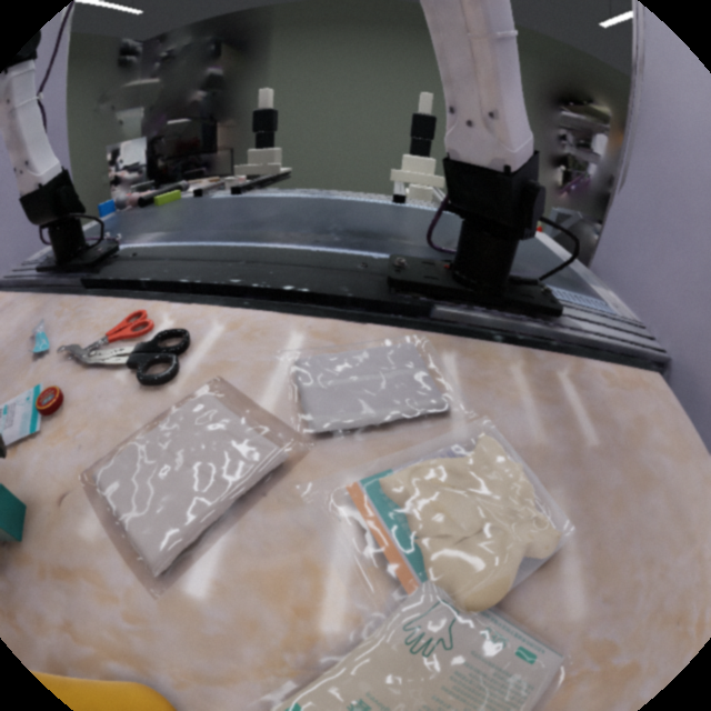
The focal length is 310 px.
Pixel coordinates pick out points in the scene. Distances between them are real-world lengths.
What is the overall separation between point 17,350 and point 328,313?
0.360m

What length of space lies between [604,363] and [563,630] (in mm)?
262

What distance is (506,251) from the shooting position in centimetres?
26.4

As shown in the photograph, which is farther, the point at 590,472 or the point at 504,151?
the point at 504,151

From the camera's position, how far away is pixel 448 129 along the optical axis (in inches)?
7.73

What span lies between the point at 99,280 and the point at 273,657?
18.01 inches

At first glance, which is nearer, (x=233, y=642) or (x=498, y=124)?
(x=233, y=642)

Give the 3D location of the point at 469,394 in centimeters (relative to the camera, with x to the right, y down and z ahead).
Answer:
(7.9, 2.7, 20.7)

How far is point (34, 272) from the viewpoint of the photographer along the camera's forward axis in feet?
1.168

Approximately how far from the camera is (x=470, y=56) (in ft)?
0.410

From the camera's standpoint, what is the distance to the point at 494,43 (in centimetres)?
11.1

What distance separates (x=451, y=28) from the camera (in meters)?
0.113

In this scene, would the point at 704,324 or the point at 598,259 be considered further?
the point at 598,259

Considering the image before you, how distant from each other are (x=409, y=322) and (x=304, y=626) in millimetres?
259

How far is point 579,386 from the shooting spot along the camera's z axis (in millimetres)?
222

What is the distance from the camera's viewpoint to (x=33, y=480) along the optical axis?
0.110 meters

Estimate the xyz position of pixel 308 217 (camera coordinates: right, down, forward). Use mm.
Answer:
(-86, -253, 530)
